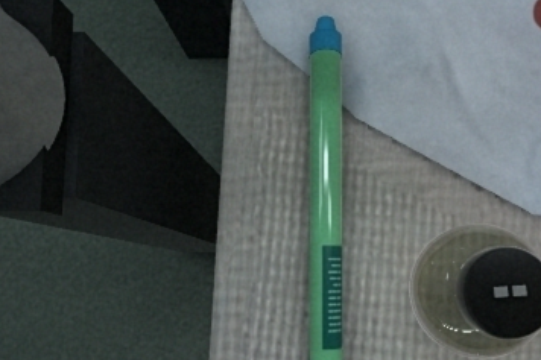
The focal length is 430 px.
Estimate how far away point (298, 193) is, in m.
0.341
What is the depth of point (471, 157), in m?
0.336
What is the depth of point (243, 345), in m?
0.329
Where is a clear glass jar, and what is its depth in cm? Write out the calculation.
Pixel: (485, 265)
Opposite edges: (430, 241), (530, 341)
Apparent size = sqrt((530 - 430)**2 + (341 - 241)**2) = 141 px
Actual size ~ 9.1 cm
Distance from the camera = focal length * actual size / apparent size = 430 * 9.1 / 141 = 27.8 cm
